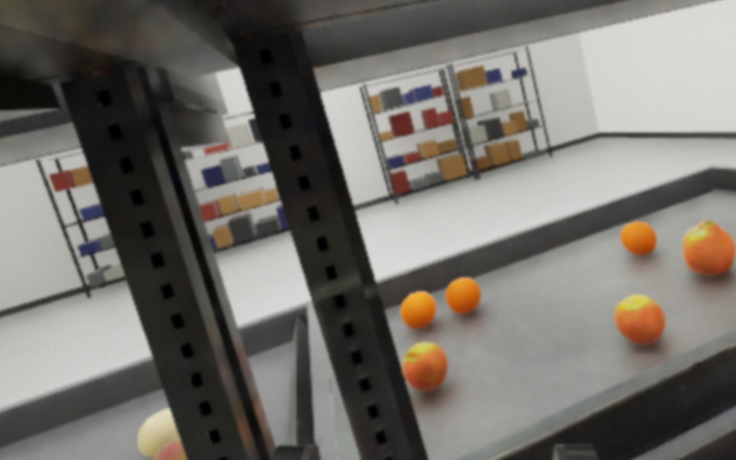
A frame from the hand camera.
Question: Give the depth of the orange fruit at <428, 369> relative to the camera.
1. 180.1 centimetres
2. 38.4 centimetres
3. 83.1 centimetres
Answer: 3

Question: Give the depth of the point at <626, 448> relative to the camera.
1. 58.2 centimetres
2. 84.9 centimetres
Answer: 1

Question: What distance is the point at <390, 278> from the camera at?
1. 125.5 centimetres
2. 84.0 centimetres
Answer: 1

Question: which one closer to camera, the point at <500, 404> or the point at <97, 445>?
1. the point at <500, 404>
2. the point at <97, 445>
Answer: 1

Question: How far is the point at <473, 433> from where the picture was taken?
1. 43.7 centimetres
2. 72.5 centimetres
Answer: 2

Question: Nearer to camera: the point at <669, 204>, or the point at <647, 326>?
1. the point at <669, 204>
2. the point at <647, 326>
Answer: 2

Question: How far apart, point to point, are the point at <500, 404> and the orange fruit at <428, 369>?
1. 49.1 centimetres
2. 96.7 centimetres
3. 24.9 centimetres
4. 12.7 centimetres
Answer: 4

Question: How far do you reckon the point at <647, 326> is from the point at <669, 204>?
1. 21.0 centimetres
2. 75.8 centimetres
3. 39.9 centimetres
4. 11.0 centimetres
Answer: 2

